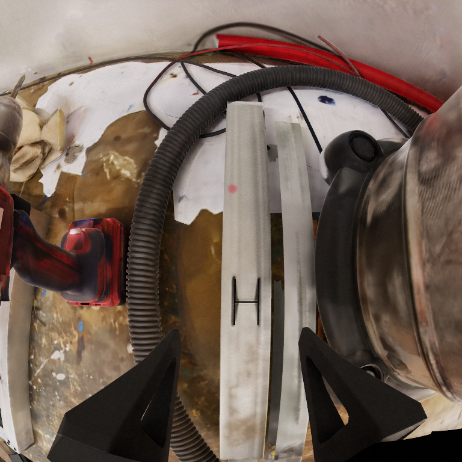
The metal stud at x=244, y=147 width?
(A) 5.0 centimeters (B) 2.4 centimeters
(A) 5.0 centimeters

How far is the metal track at x=298, y=310 from me, looking through this camera?
(A) 10.9 centimeters (B) 22.3 centimeters
(B) 22.3 centimeters

